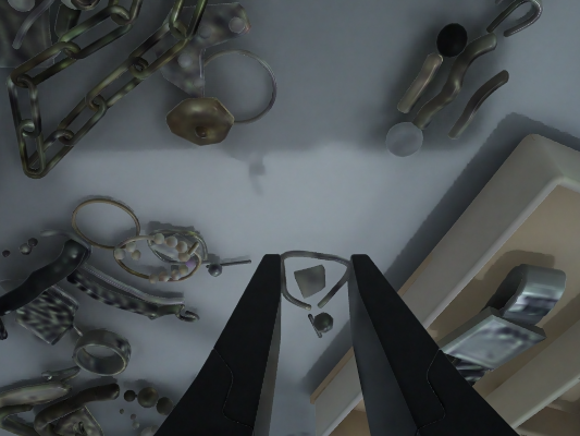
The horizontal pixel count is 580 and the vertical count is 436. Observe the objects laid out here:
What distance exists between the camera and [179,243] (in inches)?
6.95

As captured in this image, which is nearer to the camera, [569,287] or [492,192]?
[492,192]

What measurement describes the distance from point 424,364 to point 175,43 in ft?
0.312

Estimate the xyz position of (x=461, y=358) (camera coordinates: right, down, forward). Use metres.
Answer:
(0.065, 0.053, 0.204)

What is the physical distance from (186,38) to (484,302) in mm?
143

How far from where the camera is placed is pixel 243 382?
0.094 metres

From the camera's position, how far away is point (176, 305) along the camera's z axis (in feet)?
0.661

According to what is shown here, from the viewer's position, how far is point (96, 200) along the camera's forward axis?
0.170 m

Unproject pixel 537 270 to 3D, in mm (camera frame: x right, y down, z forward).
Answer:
(82, 18, 180)

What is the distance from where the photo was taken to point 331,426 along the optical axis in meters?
0.225

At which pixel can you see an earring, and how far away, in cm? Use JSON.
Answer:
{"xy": [324, 256], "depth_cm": 12.8}

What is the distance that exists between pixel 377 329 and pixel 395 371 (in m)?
0.011

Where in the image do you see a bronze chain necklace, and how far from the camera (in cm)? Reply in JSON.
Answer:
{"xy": [136, 58], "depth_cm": 13.7}

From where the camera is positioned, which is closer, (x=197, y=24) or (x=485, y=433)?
(x=485, y=433)

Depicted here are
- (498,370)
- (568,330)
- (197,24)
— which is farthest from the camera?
(498,370)

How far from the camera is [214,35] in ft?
0.438

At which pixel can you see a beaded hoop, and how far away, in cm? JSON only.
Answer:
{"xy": [152, 279], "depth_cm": 19.0}

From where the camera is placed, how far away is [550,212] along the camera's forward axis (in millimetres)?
173

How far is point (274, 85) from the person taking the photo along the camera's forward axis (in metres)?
0.145

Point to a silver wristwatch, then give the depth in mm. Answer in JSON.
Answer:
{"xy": [515, 330], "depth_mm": 187}
